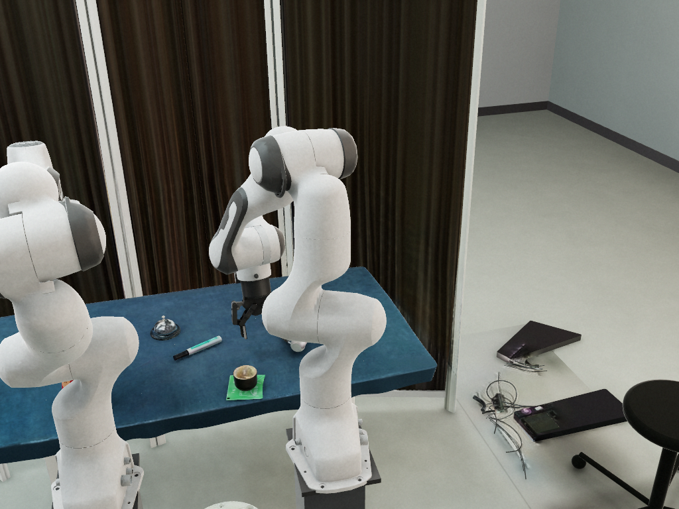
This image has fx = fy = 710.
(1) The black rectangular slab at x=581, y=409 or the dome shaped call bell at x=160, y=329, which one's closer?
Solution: the dome shaped call bell
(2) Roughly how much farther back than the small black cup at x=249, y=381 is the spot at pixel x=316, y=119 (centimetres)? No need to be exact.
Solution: 56 cm
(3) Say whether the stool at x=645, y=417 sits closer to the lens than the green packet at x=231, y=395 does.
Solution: nope
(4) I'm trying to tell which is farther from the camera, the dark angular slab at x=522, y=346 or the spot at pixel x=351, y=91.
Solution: the dark angular slab at x=522, y=346
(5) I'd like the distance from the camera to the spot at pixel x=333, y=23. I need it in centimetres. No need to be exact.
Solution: 218 cm
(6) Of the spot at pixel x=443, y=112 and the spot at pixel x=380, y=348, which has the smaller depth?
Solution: the spot at pixel x=380, y=348
